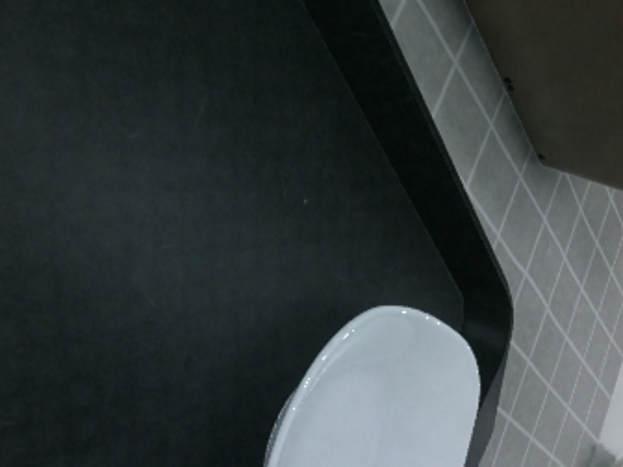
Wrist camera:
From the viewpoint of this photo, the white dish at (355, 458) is twenty-five centimetres away.
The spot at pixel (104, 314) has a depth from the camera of sixteen centimetres.
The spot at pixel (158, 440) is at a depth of eighteen centimetres.
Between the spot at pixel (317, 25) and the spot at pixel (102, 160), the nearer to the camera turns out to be the spot at pixel (102, 160).
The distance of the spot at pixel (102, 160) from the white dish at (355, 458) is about seventeen centimetres.
